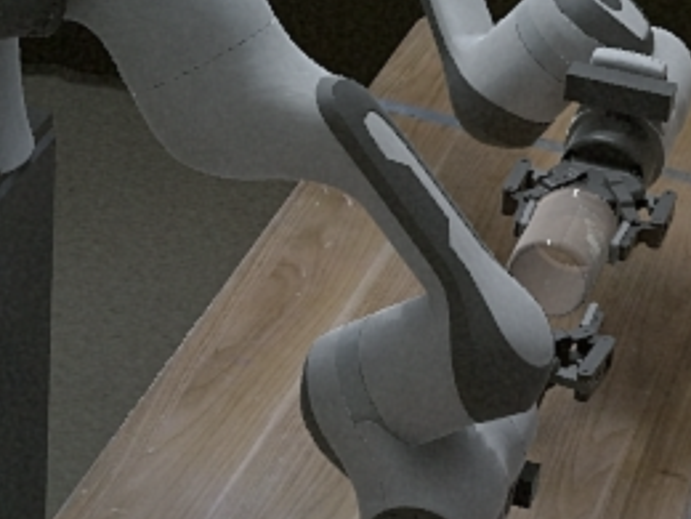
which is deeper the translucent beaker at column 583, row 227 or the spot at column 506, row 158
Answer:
The farther one is the spot at column 506, row 158.
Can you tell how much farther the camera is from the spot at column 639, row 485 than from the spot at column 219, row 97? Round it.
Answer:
45 centimetres more distance.
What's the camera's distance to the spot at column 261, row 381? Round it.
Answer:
It's about 250 centimetres away.
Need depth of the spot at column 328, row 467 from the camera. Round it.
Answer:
Maybe 240 centimetres.
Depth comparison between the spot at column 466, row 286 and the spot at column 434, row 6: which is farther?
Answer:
I'd go with the spot at column 434, row 6.
